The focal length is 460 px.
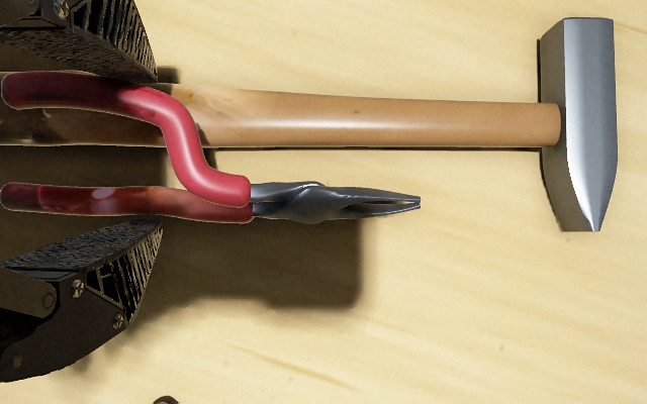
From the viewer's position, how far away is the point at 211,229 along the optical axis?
8.62 inches

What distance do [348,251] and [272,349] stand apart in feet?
0.192

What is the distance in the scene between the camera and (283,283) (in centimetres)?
21.8

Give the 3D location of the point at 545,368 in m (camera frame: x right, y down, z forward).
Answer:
(0.106, 0.080, 0.218)

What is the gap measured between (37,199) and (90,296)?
7.8 centimetres

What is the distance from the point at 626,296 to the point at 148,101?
9.22 inches

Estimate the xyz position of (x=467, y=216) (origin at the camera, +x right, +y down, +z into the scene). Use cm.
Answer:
(7.1, 0.7, 22.3)

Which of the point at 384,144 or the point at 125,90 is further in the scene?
the point at 384,144

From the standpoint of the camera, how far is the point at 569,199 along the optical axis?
0.207 meters

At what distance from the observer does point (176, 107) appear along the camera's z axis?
0.554 feet

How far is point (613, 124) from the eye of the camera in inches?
8.03

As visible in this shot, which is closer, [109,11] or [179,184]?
[109,11]

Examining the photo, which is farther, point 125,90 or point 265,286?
point 265,286

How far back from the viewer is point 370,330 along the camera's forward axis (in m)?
0.217

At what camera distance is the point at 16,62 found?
0.223 m

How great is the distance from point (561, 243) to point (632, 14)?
0.125m

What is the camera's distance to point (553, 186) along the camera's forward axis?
21.7 cm
